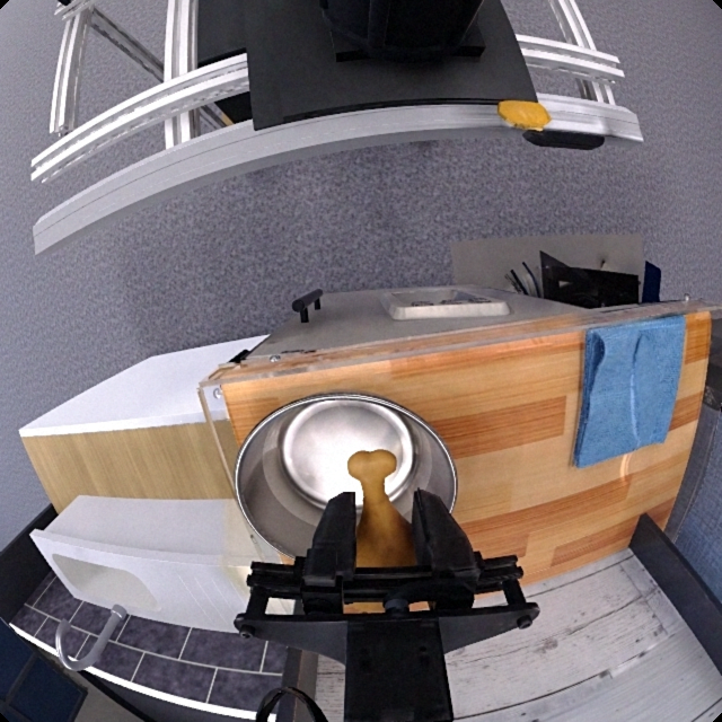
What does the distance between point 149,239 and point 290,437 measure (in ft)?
2.638

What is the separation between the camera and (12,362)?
0.819 m

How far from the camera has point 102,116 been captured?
150mm

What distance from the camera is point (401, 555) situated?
134 mm

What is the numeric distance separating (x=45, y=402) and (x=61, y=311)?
35.9 centimetres

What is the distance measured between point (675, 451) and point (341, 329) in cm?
33.8

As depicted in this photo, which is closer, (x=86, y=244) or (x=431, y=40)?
(x=431, y=40)

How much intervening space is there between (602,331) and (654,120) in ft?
3.772

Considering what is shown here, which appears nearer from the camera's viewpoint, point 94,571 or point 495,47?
point 495,47

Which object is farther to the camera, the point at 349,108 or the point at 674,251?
the point at 674,251

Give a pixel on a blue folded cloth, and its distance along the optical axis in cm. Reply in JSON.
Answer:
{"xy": [623, 360], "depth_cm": 18.8}

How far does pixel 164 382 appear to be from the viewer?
48.5 cm

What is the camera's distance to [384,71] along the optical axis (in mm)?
146

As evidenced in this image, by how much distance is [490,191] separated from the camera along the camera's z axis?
713mm

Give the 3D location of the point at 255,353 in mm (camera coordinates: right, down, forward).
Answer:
(-71, -5, 228)

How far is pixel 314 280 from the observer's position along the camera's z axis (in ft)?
2.531

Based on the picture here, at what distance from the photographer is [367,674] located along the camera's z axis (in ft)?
0.215

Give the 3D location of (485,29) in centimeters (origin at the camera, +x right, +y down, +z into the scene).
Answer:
(7.8, -20.7, 13.6)
